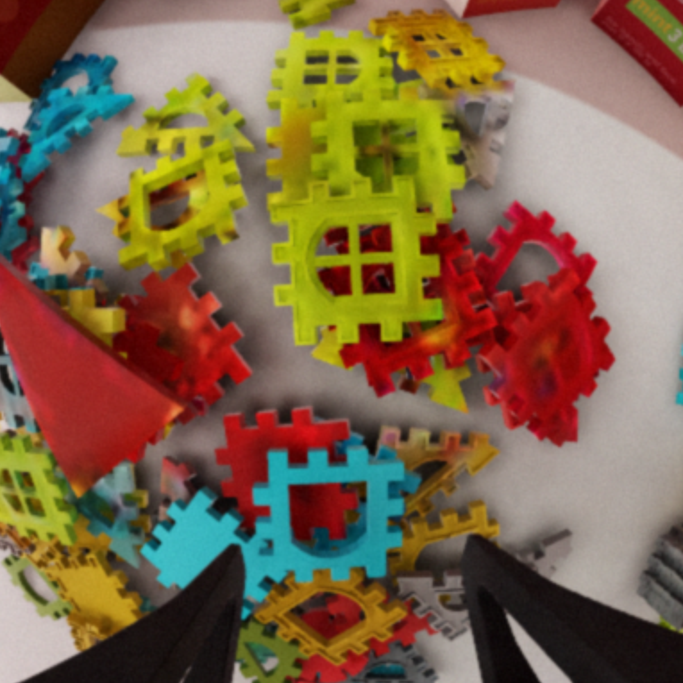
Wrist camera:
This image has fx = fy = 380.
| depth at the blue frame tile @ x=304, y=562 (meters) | 0.12 |
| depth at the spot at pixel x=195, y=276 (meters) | 0.13 |
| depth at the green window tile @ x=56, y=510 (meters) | 0.11 |
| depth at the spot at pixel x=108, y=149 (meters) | 0.14 |
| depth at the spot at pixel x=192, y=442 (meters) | 0.15 |
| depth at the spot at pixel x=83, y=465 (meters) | 0.09 |
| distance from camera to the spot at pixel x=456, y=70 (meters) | 0.12 |
